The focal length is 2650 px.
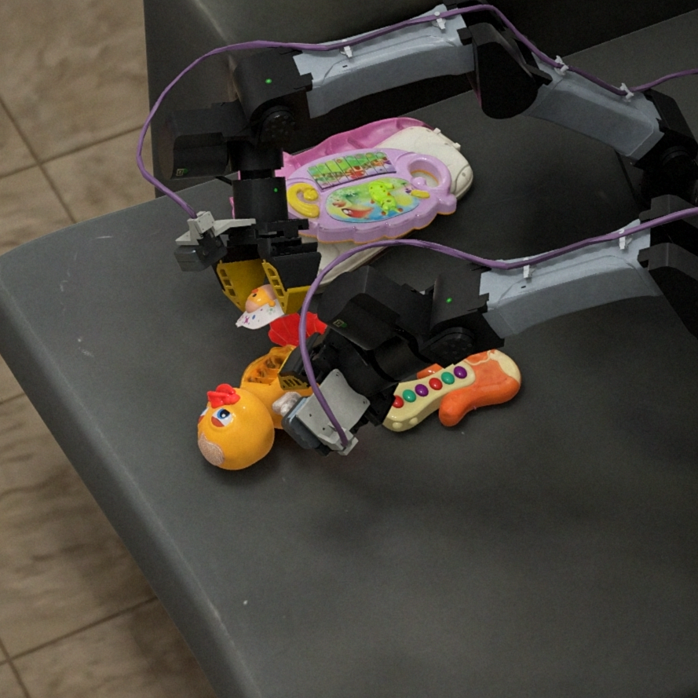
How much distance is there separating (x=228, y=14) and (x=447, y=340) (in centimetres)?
64.0

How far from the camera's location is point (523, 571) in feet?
8.970

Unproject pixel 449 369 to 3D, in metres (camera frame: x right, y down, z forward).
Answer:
(0.109, 0.022, 2.864)

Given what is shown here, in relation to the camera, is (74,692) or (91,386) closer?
(91,386)

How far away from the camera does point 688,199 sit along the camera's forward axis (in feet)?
9.932

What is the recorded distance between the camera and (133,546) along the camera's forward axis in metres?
2.829

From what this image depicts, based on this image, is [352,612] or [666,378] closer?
[352,612]

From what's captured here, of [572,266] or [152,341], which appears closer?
[572,266]

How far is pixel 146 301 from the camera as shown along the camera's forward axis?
2.947 metres

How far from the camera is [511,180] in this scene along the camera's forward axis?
10.113 feet

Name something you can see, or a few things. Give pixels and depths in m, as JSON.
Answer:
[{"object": "white round duckling toy", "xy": [261, 301], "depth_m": 2.781}, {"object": "lilac toy piano", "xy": [359, 210], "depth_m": 2.950}]

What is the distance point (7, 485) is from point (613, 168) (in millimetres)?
857

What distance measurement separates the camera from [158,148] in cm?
277.2

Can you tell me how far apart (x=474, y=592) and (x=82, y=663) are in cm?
63.7

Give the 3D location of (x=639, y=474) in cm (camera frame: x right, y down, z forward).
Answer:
(30.9, 13.4, 281.8)

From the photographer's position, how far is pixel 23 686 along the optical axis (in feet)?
10.273

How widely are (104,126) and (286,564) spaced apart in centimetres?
114.5

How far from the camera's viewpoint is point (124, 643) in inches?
124.85
